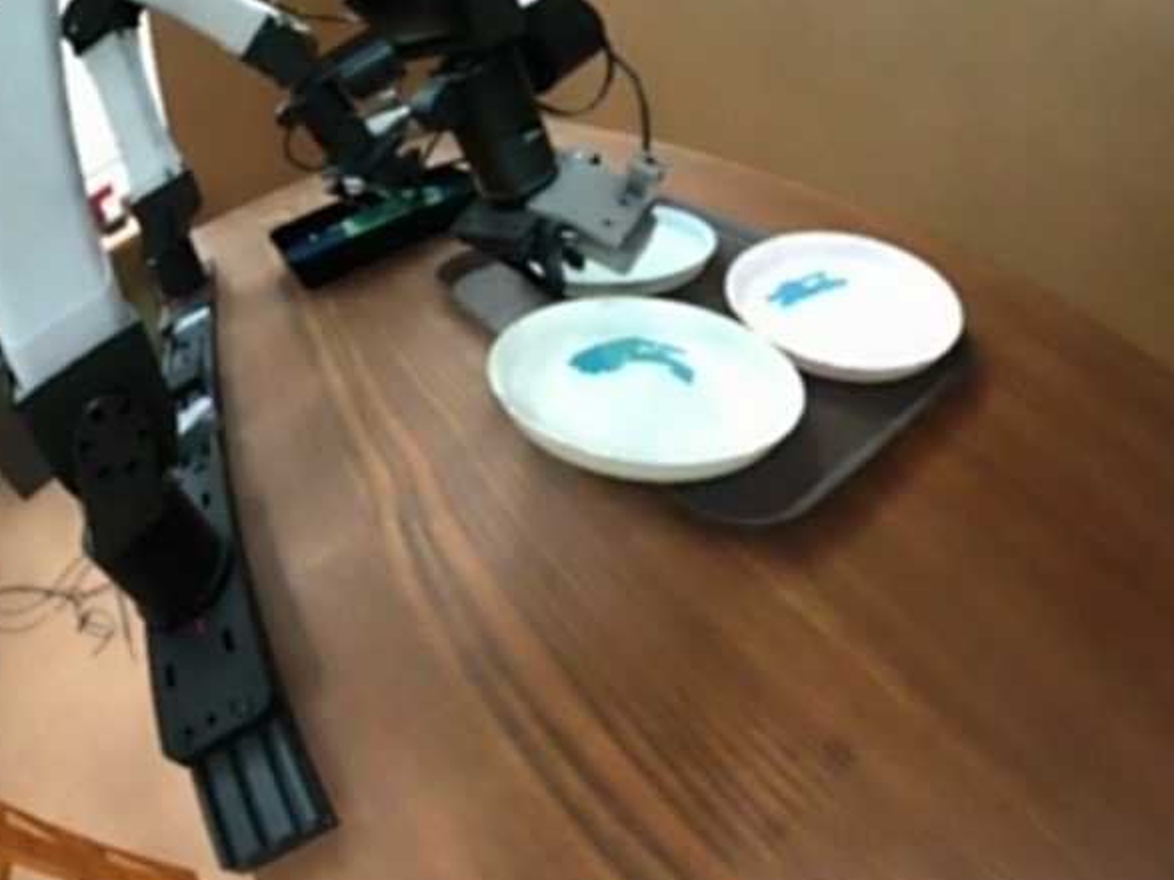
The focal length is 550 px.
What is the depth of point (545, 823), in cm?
18.1
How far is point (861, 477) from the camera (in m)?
0.303
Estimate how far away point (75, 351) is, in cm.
12.1
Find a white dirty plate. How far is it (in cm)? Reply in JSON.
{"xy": [733, 397], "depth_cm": 33.4}
